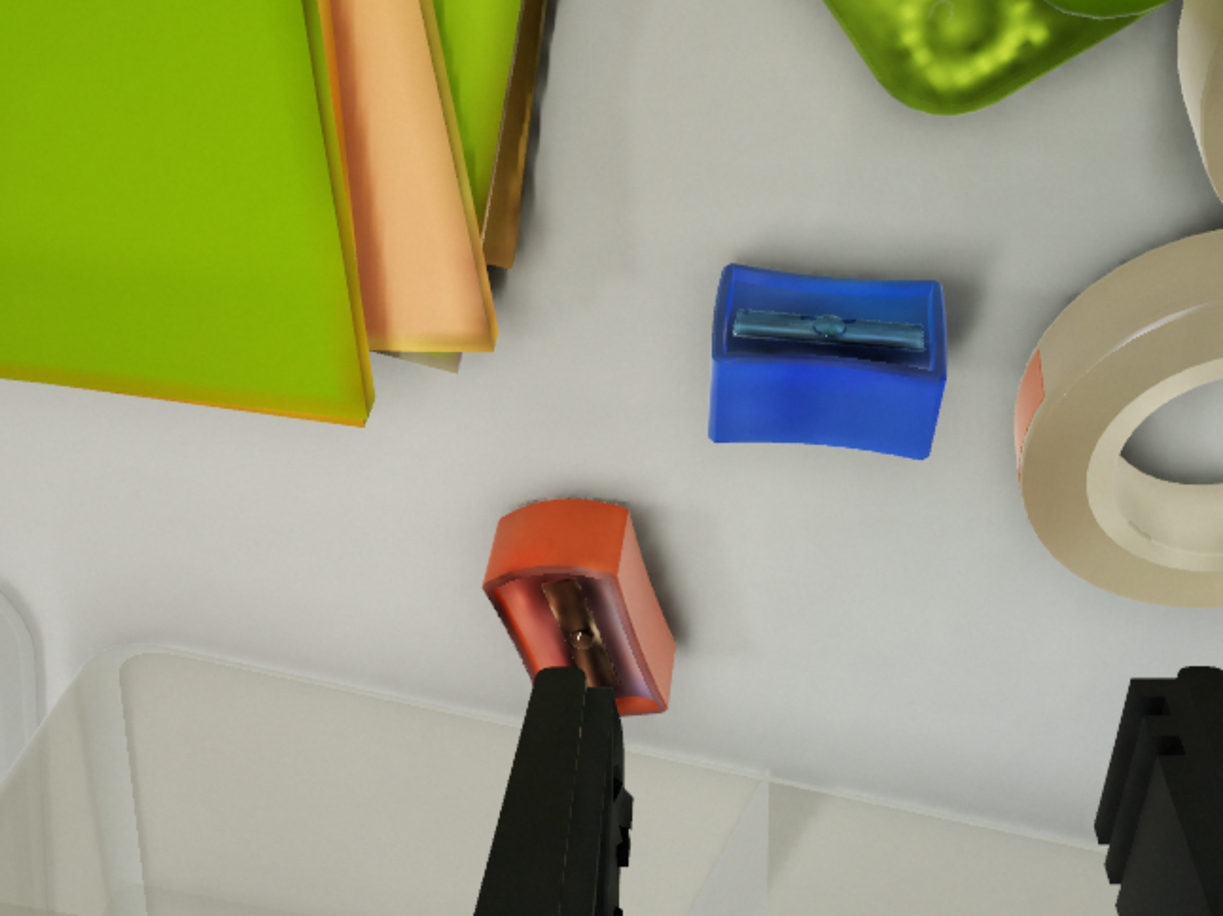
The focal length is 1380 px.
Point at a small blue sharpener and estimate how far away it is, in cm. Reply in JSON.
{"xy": [830, 368], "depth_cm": 14.8}
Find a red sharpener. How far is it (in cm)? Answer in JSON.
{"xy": [587, 604], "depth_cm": 19.0}
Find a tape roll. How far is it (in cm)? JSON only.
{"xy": [1063, 432], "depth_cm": 15.7}
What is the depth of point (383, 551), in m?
0.20
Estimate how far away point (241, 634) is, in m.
0.22
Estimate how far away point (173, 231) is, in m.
0.13
